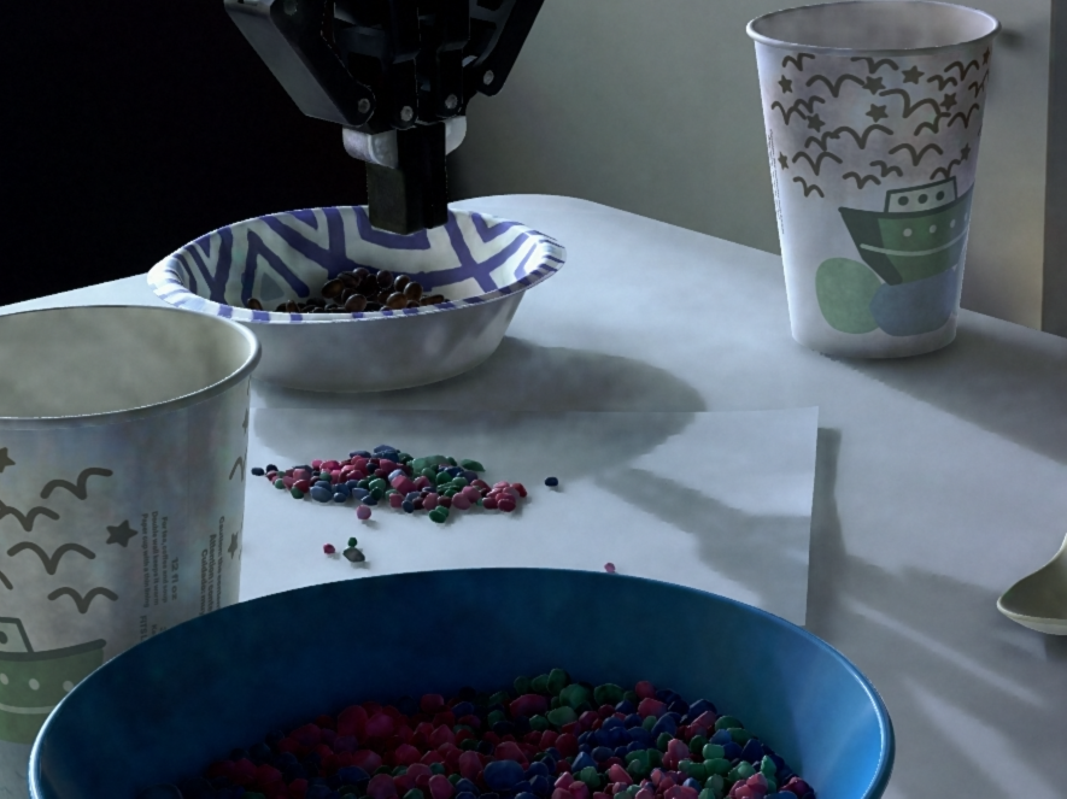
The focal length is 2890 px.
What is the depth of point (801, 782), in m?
0.61
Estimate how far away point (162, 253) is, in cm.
180.7
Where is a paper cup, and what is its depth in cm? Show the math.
Location: (900, 233)
Edge pixels: (874, 0), (874, 357)
Span in pixels = 357 - 0 = 357 px
True span ≈ 13.5 cm
Distance from the camera = focal length × true span / span in pixels = 2890 × 13.5 / 357 = 109.3 cm
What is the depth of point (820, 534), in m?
0.87
